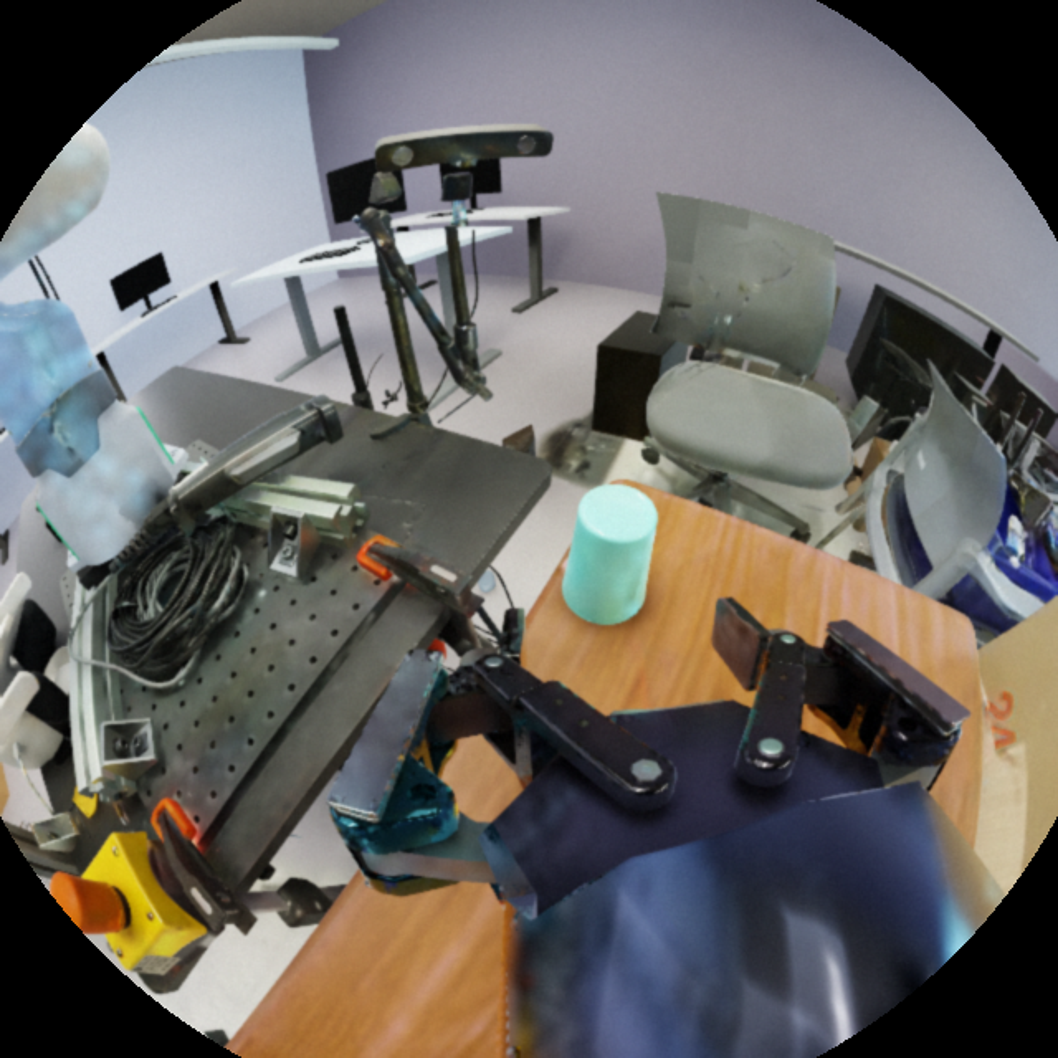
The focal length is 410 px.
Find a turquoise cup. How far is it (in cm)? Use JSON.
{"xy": [615, 551], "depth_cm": 18.5}
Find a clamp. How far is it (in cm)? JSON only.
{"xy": [169, 822], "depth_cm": 14.8}
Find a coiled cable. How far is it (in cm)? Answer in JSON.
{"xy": [159, 579], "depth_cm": 26.9}
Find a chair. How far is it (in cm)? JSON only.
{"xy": [948, 438], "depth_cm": 43.5}
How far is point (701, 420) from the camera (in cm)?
79.3
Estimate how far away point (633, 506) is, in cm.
19.5
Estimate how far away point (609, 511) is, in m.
0.193
